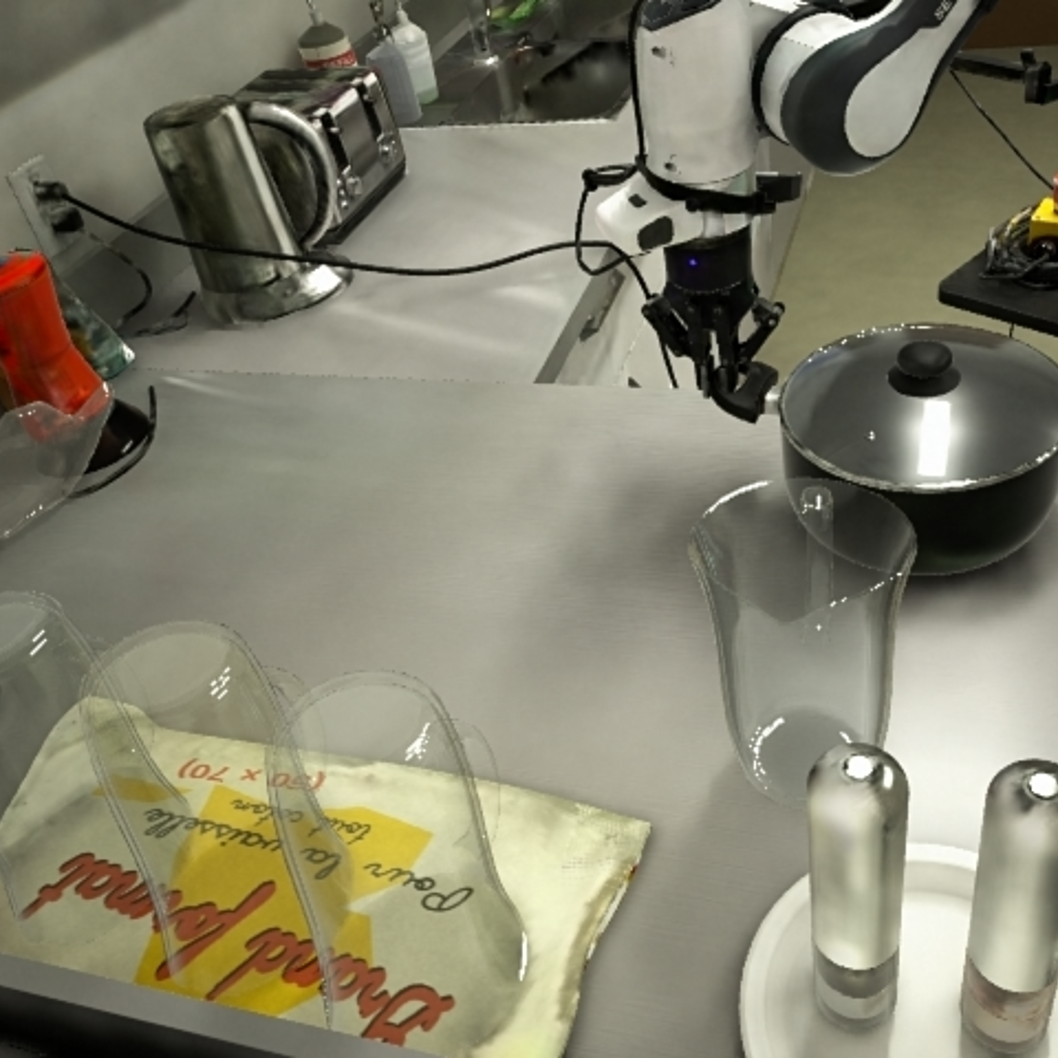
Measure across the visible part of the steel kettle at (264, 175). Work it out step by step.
Physical span ~ 21.9 cm
Opposite edges: (156, 162), (337, 184)
Apparent span = sqrt((337 - 156)**2 + (184 - 162)**2) = 182 px
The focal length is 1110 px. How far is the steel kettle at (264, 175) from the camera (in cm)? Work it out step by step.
Distance from the camera = focal length * physical span / apparent span = 1110 * 21.9 / 182 = 133.6 cm
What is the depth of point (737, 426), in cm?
114.8
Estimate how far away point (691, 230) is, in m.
0.88
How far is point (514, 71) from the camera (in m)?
2.25
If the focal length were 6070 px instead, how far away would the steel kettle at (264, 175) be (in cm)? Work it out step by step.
Distance from the camera = focal length * physical span / apparent span = 6070 * 21.9 / 182 = 730.4 cm
